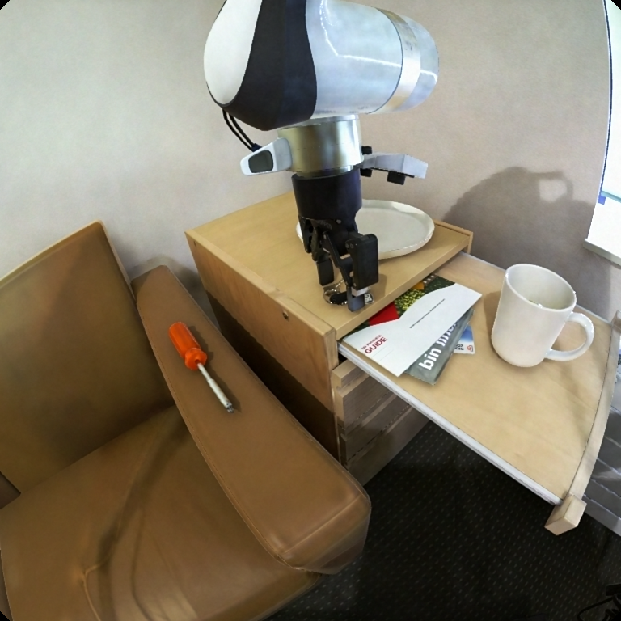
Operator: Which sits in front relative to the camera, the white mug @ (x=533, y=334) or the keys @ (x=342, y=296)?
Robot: The white mug.
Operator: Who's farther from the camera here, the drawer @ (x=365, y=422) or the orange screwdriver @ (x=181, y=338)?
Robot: The drawer.
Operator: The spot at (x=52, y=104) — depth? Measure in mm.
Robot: Approx. 433 mm.
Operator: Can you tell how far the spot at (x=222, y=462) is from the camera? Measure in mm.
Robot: Approx. 263 mm.
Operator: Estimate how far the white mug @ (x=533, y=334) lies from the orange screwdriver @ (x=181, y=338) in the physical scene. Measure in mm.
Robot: Approx. 433 mm.
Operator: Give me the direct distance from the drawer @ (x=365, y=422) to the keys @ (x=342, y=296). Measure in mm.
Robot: Approx. 258 mm.
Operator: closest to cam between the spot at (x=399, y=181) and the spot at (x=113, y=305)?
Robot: The spot at (x=399, y=181).
